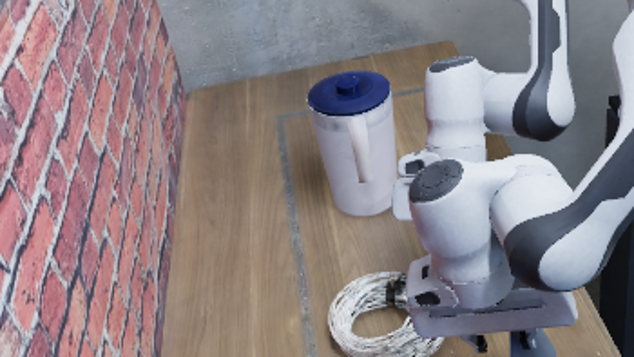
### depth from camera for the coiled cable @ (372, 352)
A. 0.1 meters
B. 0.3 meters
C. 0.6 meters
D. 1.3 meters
D. 1.3 meters

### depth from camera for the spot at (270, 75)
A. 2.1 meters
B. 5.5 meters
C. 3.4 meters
A. 2.1 meters

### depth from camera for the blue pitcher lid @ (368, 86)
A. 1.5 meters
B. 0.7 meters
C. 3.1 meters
A. 1.5 meters

